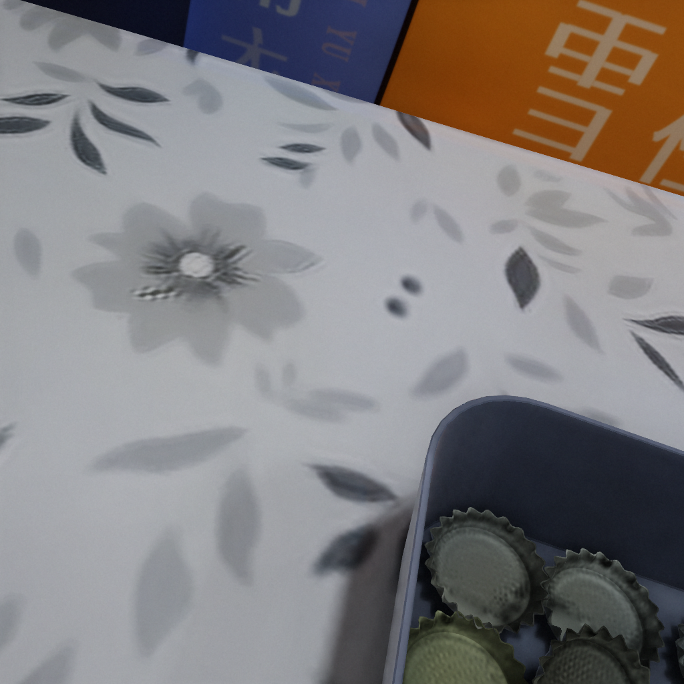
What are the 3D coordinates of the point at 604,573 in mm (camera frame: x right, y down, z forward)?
(68, 60, 193)

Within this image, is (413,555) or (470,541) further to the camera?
(470,541)

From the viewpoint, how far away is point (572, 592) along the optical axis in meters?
0.188

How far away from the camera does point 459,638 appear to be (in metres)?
0.170

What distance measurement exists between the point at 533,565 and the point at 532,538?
0.036ft

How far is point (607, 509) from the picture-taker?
189mm

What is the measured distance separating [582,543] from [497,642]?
42mm

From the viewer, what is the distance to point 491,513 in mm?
191

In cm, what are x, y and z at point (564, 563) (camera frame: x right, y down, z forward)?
(5.6, 5.6, 18.9)

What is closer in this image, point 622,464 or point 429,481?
point 429,481

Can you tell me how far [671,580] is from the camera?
0.198 meters

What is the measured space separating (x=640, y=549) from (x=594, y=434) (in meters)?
0.040

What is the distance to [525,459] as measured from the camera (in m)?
0.184

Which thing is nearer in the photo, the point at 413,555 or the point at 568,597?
the point at 413,555

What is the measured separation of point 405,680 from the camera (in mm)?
160

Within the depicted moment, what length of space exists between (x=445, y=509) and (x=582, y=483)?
0.035 meters

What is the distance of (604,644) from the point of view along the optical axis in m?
0.168
